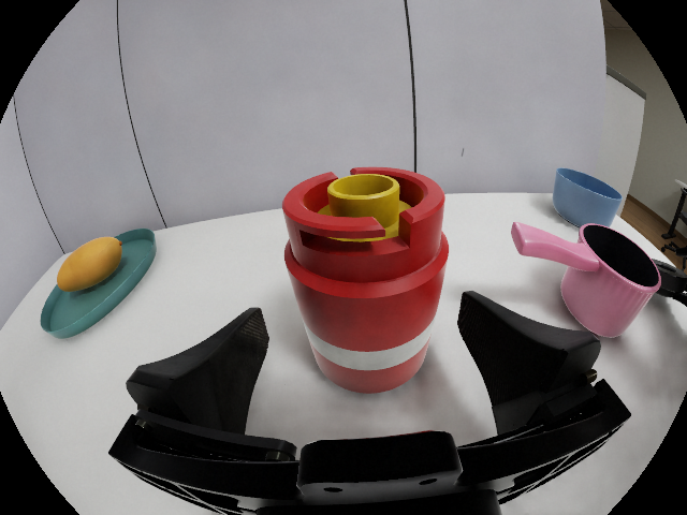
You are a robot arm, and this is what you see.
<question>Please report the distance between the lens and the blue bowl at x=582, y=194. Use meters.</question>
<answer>0.21 meters</answer>
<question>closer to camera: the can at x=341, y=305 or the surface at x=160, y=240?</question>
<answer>The can at x=341, y=305</answer>
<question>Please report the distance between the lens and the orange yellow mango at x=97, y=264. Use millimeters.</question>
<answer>209 millimeters</answer>
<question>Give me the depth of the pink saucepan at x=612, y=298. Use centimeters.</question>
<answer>10 centimeters</answer>
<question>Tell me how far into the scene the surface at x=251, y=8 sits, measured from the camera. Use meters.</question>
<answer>0.19 meters</answer>
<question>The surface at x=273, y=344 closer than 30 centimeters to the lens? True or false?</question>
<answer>True</answer>
